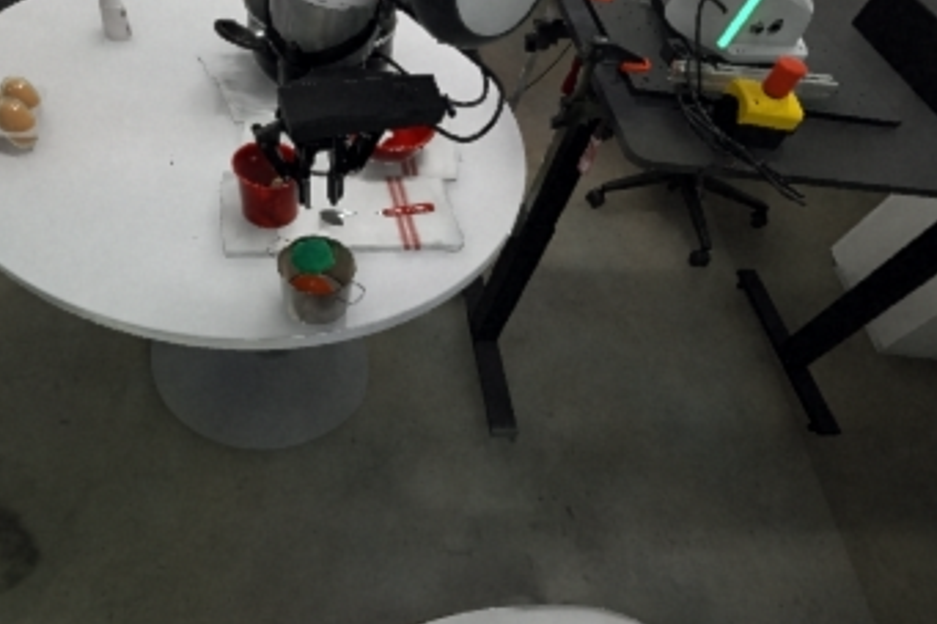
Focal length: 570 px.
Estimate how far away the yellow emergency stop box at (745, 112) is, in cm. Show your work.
Actual span ≈ 10.6 cm
Endpoints: (717, 102), (796, 130)
Span in pixels = √((796 - 717)² + (130 - 102)²) = 84 px
Depth = focal length × actual span / span in pixels = 570 × 10.6 / 84 = 71.9 cm
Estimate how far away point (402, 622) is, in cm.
119.5
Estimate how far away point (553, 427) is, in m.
1.521
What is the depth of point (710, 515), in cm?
146.8
